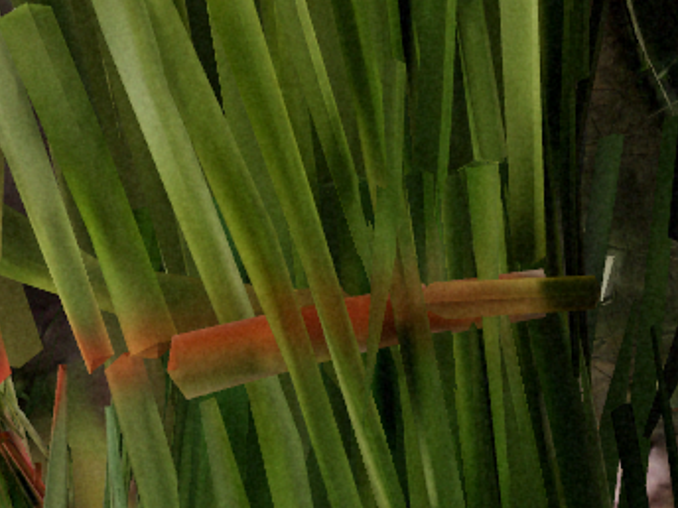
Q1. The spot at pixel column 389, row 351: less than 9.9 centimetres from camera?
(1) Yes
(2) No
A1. 2

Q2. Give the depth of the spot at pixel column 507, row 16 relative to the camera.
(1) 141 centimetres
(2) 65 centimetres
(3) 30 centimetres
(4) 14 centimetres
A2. 4

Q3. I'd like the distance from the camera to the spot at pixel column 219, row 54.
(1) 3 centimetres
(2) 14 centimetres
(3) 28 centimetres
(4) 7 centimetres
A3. 2

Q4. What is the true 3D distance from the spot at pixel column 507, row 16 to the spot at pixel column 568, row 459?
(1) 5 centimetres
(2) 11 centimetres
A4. 1

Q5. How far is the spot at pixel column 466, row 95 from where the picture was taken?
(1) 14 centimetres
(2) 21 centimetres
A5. 1

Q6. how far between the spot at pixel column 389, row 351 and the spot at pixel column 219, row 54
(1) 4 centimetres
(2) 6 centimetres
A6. 1

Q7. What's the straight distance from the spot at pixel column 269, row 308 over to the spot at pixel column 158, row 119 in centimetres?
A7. 2 centimetres

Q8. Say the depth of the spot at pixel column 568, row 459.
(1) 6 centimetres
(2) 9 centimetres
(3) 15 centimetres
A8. 3

